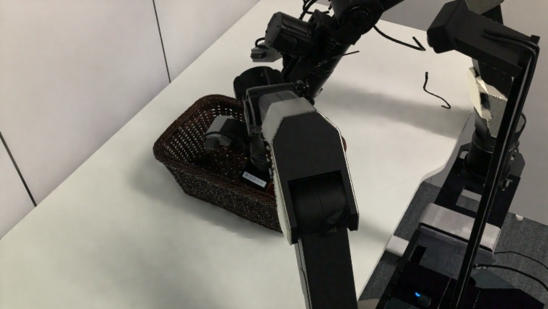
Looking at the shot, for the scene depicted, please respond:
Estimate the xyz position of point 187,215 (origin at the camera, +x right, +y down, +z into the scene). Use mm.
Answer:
(-149, 105, 1026)

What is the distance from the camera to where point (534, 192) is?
1843 mm

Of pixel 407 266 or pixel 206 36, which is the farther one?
pixel 206 36

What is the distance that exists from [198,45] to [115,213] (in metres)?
0.48

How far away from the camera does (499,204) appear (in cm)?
114.7

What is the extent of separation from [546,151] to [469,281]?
0.83m

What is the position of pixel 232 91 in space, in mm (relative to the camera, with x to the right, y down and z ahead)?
(-87, -132, 1260)

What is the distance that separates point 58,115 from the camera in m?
1.04

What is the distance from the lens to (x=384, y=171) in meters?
1.08

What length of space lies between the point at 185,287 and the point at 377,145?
17.64 inches

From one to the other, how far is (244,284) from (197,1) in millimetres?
657

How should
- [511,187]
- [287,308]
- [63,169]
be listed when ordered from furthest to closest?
[511,187] → [63,169] → [287,308]

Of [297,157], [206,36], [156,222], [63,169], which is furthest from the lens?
[206,36]

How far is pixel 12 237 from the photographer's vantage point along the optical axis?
1008 mm

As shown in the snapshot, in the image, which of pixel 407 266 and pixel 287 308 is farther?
pixel 407 266

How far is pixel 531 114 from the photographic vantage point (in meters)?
1.68

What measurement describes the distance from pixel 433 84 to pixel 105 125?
0.67 metres

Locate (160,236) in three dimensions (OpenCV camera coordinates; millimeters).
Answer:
(-190, 136, 996)

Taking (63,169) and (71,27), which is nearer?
(71,27)

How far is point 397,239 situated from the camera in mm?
1790

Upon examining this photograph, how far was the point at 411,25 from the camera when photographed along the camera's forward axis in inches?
66.59

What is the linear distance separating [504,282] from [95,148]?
0.79 m

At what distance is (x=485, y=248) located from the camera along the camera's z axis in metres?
1.08
